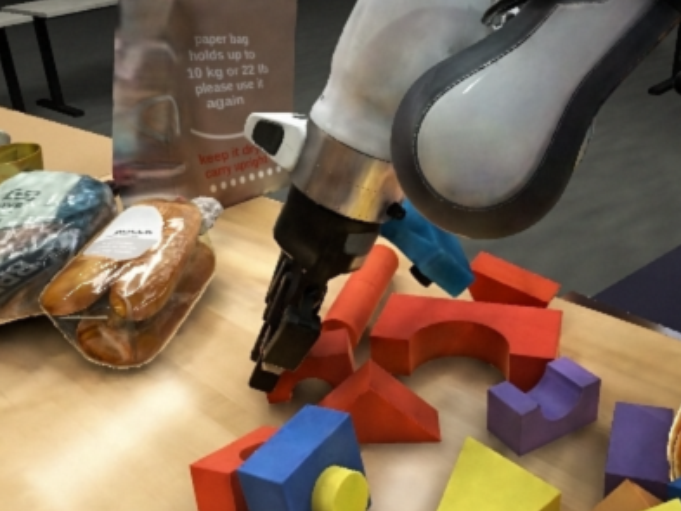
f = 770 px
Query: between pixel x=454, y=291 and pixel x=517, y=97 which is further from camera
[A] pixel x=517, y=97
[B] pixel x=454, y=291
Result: [B] pixel x=454, y=291
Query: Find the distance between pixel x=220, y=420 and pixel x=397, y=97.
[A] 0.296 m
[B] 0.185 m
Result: [A] 0.296 m
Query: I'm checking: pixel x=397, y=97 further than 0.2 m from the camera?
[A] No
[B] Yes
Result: [B] Yes
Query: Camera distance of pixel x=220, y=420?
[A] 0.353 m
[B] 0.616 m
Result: [B] 0.616 m
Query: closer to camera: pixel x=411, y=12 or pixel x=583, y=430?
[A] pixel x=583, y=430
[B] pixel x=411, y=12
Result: [B] pixel x=411, y=12
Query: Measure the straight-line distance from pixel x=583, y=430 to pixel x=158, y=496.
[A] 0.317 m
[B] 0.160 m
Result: [A] 0.317 m
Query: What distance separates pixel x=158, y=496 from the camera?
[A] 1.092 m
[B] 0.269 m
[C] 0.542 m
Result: [C] 0.542 m
